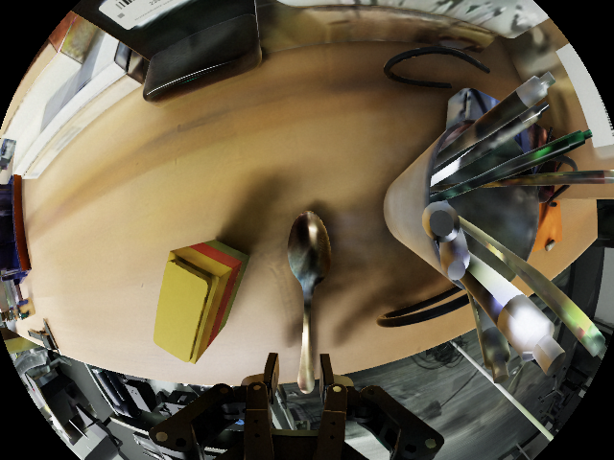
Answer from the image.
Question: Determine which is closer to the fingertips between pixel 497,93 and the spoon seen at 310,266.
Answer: spoon seen at 310,266

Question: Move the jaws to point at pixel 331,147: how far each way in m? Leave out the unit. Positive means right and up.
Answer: [0.024, 0.161]

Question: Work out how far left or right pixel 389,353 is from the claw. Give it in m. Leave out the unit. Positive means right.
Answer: 0.077

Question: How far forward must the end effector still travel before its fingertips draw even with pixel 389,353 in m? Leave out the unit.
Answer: 0.014

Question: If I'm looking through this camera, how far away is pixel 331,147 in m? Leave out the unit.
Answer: 0.153

